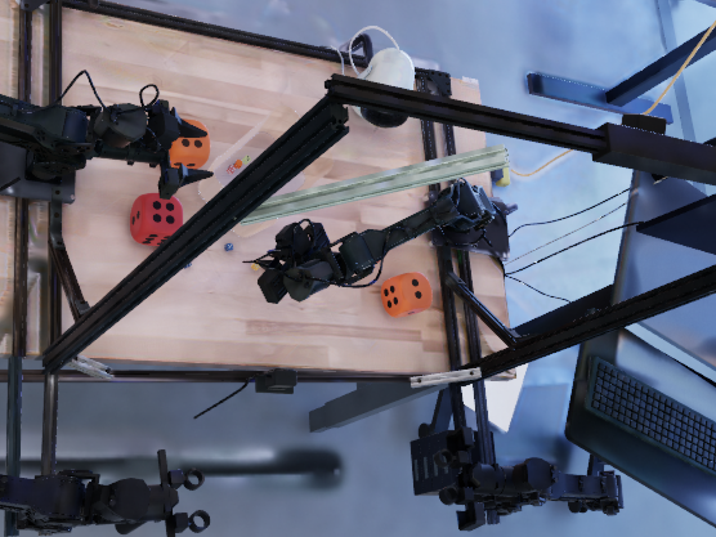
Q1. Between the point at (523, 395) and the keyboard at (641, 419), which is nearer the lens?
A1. Comparing how far the keyboard at (641, 419) and the point at (523, 395) are from the camera, the nearer is the keyboard at (641, 419).

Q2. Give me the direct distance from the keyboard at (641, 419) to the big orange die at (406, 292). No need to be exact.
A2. The estimated distance from the big orange die at (406, 292) to the keyboard at (641, 419) is 2 feet.

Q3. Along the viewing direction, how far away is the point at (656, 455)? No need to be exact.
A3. Measured from the camera, the point at (656, 455) is 8 feet away.

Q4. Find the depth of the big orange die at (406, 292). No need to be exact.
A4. From where the picture was taken, the big orange die at (406, 292) is about 7 feet away.

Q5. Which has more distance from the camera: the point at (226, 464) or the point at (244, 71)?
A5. Of the point at (244, 71) and the point at (226, 464), the one with the larger depth is the point at (226, 464).

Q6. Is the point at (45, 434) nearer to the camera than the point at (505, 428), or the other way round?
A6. Of the point at (505, 428) and the point at (45, 434), nearest the camera position is the point at (45, 434).

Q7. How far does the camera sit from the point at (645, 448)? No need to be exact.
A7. The z-distance from the camera to the point at (645, 448) is 8 feet.

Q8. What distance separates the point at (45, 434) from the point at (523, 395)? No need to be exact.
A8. Measured in 3D, the distance from the point at (45, 434) to the point at (523, 395) is 7 feet.

